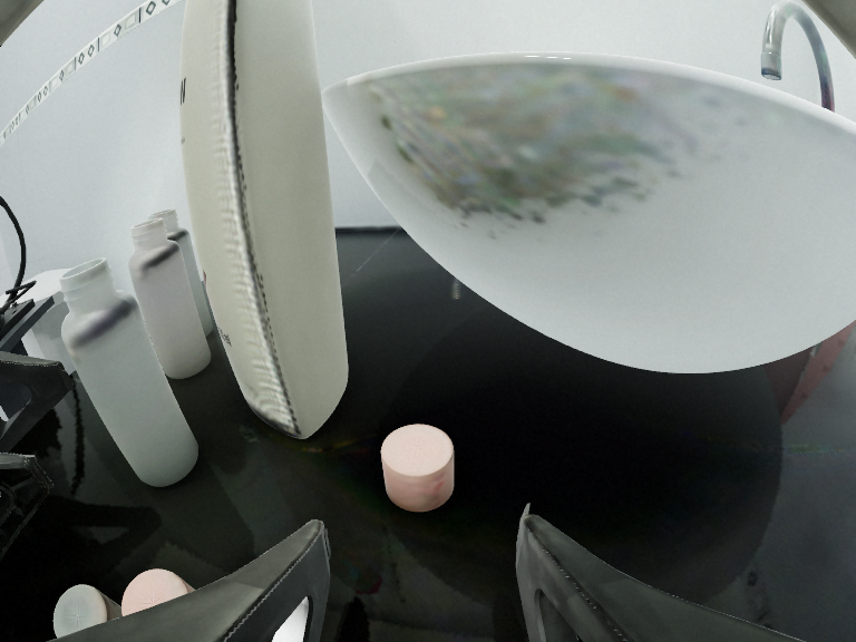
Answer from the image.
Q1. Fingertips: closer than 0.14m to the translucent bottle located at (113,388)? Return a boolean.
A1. True

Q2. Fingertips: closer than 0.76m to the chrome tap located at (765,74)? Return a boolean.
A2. True

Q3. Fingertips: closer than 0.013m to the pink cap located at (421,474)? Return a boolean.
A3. False

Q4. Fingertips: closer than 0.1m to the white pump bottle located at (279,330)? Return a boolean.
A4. True

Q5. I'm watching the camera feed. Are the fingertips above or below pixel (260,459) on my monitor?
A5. Below

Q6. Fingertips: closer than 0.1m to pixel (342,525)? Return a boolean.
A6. True

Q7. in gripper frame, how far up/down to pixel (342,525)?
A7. Down by 0.020m

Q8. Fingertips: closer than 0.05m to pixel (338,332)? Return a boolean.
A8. False

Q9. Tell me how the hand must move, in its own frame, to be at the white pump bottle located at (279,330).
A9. Left by 0.050m / up by 0.041m / forward by 0.050m

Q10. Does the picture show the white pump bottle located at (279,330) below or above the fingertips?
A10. Above

